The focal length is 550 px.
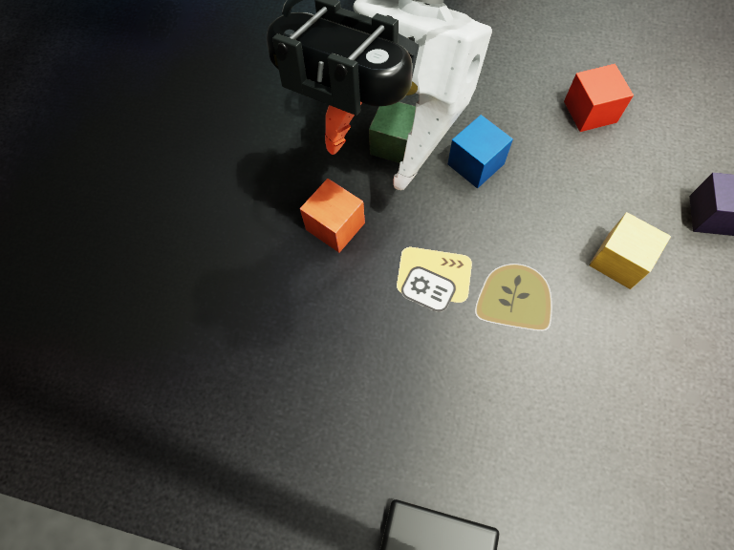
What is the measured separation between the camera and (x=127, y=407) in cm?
33.8

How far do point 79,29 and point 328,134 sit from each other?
0.892 ft

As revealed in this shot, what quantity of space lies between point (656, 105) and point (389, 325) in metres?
0.263

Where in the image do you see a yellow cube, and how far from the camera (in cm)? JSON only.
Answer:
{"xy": [633, 252], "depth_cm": 33.5}

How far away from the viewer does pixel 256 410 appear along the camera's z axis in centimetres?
33.5

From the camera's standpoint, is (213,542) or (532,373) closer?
(213,542)

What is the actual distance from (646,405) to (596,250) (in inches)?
4.04

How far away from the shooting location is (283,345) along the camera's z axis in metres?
0.350

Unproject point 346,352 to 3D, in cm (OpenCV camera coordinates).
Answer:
(-1.3, 4.9, 34.7)

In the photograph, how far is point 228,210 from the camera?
38.9cm

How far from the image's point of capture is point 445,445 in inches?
12.75

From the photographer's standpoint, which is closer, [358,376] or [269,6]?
[358,376]

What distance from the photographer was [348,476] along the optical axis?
1.046ft

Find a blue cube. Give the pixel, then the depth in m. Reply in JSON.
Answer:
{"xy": [476, 159], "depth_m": 0.365}

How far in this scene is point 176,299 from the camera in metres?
0.364

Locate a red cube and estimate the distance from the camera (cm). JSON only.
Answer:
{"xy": [603, 95], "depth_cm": 38.0}

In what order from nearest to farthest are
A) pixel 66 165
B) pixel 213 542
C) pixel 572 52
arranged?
pixel 213 542
pixel 66 165
pixel 572 52

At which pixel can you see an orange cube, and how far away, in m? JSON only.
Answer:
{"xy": [325, 216], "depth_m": 0.351}

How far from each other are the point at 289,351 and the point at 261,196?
11.6cm

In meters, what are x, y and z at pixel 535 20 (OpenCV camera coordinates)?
(0.137, -0.206, 0.448)

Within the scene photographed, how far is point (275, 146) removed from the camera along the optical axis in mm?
409
